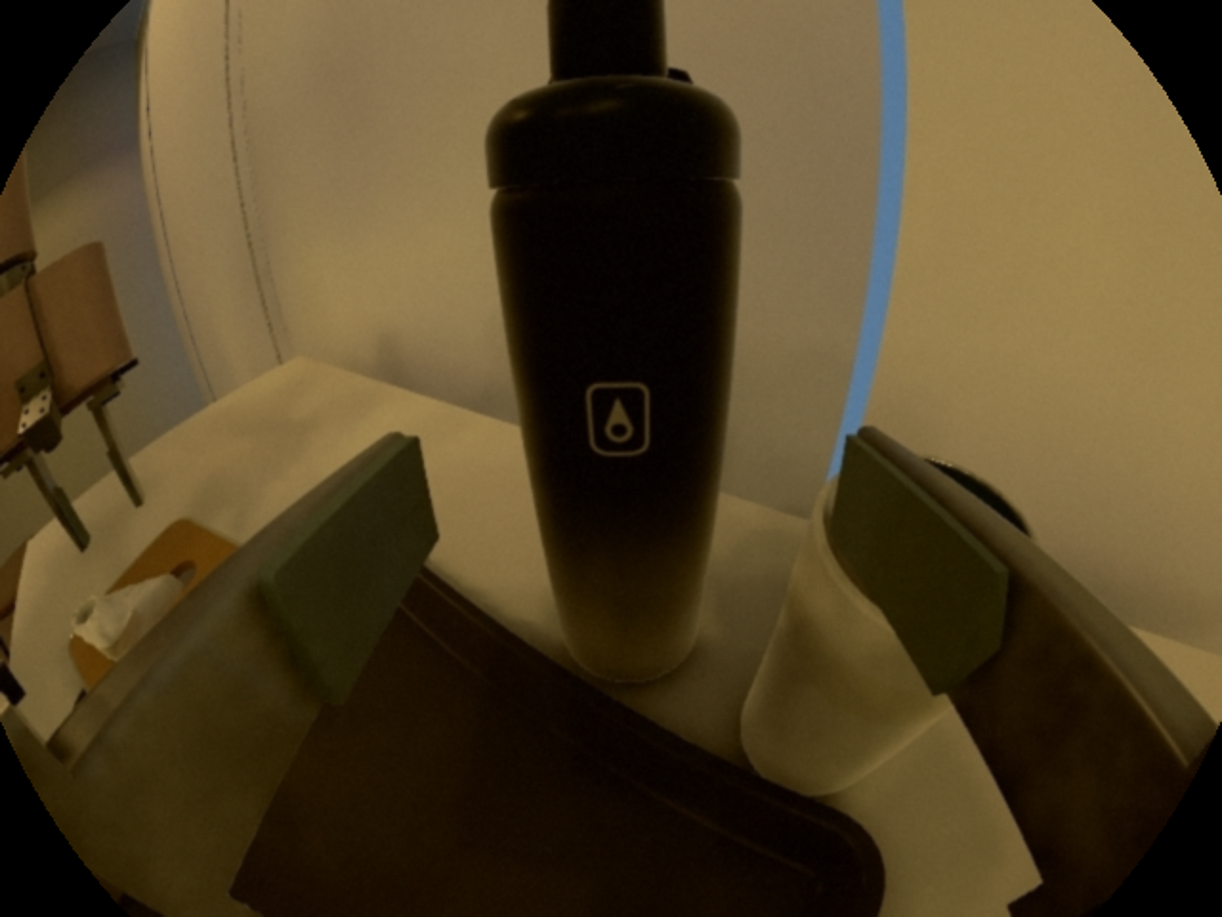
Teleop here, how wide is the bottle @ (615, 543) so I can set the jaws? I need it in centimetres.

Approximately 6.5cm

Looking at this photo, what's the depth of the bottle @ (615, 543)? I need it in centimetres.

Approximately 14.8cm

